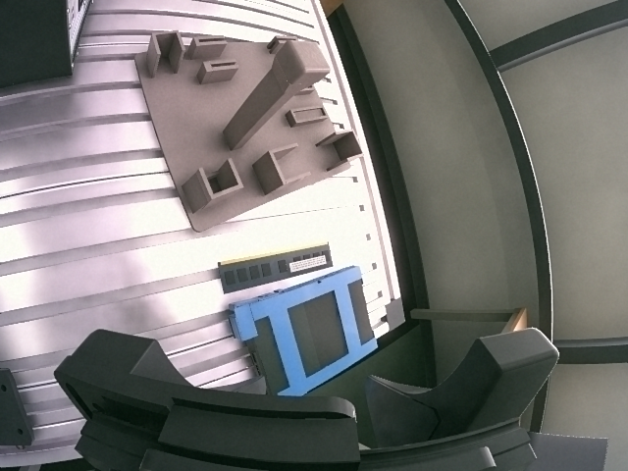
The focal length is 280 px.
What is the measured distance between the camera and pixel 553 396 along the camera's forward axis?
961mm

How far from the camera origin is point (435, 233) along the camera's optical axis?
155.4 cm

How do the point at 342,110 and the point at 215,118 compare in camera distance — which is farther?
the point at 342,110

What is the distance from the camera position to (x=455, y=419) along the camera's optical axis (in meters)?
0.051

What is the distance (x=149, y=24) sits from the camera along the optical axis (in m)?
0.219

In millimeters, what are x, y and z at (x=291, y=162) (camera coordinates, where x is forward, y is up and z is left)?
(306, 82, 25)

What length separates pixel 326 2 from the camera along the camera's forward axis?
134.2 centimetres

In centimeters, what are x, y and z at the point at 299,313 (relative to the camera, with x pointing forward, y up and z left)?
(26.4, -7.6, 1.4)

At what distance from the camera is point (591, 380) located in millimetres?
788

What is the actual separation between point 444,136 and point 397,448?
1644mm

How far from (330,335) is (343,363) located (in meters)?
0.039

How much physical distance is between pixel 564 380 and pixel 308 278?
65.39 inches

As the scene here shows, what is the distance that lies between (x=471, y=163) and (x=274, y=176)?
1.398 m

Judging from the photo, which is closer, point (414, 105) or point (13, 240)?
point (13, 240)

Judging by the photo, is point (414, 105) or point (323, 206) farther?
point (414, 105)

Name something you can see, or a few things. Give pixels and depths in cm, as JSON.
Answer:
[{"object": "memory module", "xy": [282, 264], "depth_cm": 28.2}, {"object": "disk", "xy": [300, 327], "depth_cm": 26.2}, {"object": "grey parts holder", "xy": [267, 147], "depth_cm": 28.9}]

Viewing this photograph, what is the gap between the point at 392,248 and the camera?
1.640 meters

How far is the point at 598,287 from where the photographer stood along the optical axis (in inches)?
31.61
